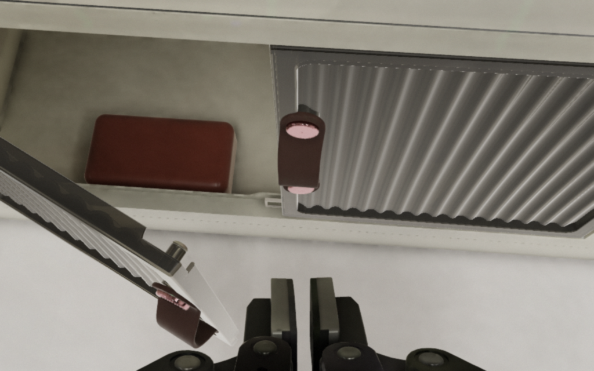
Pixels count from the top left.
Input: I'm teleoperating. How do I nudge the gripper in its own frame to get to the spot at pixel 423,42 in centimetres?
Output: 4.1 cm right / 7.4 cm up / 4.8 cm forward
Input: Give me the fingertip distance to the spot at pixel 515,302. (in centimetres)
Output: 29.9 cm
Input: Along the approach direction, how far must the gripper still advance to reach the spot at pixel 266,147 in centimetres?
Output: 29.5 cm
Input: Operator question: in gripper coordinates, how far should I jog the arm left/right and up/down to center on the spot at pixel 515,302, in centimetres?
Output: 15.1 cm right / 11.1 cm down
